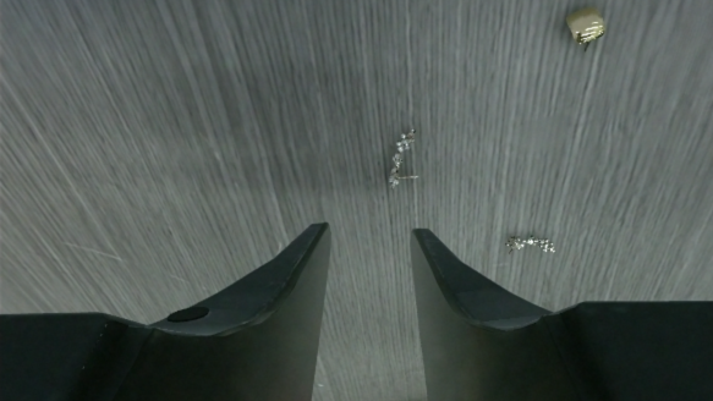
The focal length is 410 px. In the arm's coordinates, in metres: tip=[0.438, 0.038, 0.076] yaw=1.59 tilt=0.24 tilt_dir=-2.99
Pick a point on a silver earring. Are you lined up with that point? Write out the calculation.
Silver earring: pixel (546, 245)
Going straight down, the gripper lands at: (373, 156)
Offset right in the picture ~ 0.085 m
Offset up in the picture ~ -0.048 m
Picture right, in the arm's axes = (cos(yaw), sin(yaw)) = (cos(1.59), sin(1.59)) = (-0.019, 1.000)
Picture up, in the arm's axes = (-sin(yaw), cos(yaw)) = (-1.000, -0.019)
Move = offset right * picture right + offset up * picture up = 0.085 * (-0.019, 1.000) + (-0.048) * (-1.000, -0.019) = (0.046, 0.086) m
Target = tip + move = (0.438, 0.038) + (0.046, 0.086) = (0.484, 0.124) m
Length of the move = sqrt(0.046**2 + 0.086**2) = 0.098 m
Lined up (within 0.02 m)? 0.098 >= 0.02, so no
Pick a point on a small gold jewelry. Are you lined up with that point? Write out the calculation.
Small gold jewelry: pixel (582, 27)
Going straight down, the gripper lands at: (373, 156)
Offset right in the picture ~ 0.071 m
Offset up in the picture ~ 0.058 m
Picture right, in the arm's axes = (cos(yaw), sin(yaw)) = (cos(1.59), sin(1.59)) = (-0.019, 1.000)
Picture up, in the arm's axes = (-sin(yaw), cos(yaw)) = (-1.000, -0.019)
Move = offset right * picture right + offset up * picture up = 0.071 * (-0.019, 1.000) + 0.058 * (-1.000, -0.019) = (-0.059, 0.070) m
Target = tip + move = (0.438, 0.038) + (-0.059, 0.070) = (0.379, 0.108) m
Length of the move = sqrt((-0.059)**2 + 0.070**2) = 0.092 m
Lined up (within 0.02 m)? 0.092 >= 0.02, so no
